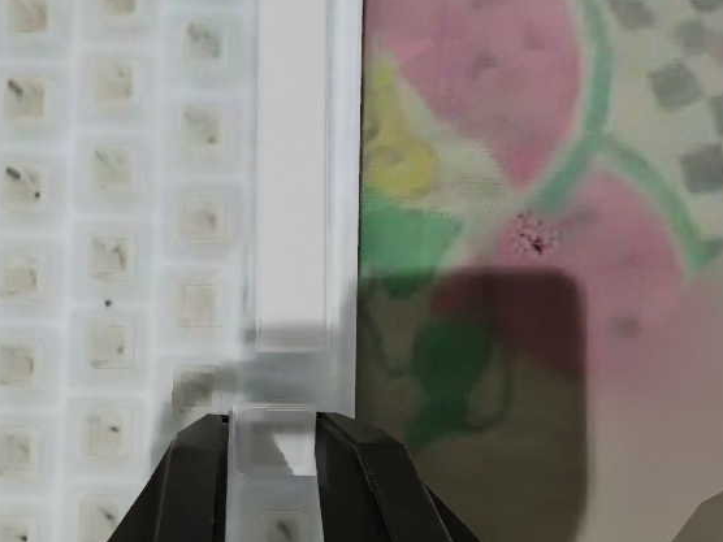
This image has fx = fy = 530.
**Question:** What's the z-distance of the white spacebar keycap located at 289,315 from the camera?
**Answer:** Its depth is about 114 mm.

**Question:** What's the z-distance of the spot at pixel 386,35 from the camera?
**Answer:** Its depth is about 147 mm.

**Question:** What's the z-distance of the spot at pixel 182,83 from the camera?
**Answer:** Its depth is about 124 mm.

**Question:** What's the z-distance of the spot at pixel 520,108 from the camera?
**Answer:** Its depth is about 147 mm.

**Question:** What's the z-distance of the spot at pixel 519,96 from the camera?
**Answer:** Its depth is about 148 mm.

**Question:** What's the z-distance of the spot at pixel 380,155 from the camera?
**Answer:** Its depth is about 139 mm.

